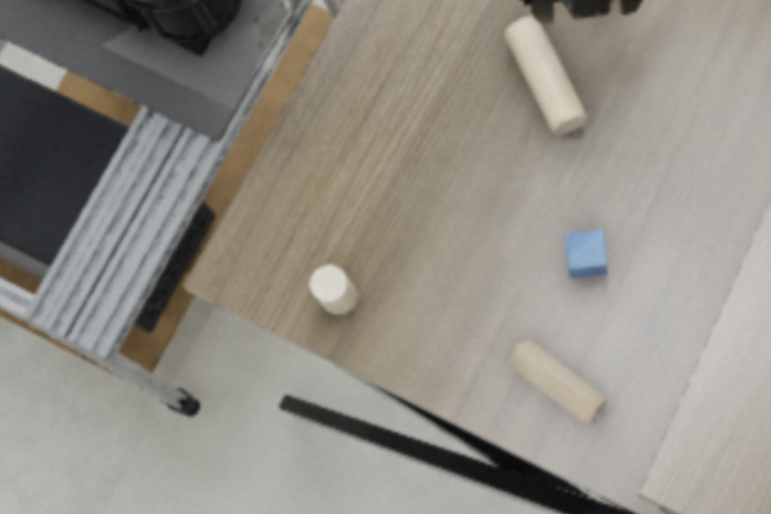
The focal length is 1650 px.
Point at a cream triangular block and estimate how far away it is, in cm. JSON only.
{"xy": [569, 399], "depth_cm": 127.9}
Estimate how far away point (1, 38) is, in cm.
140.8
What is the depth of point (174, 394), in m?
1.959
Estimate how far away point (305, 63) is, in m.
1.965
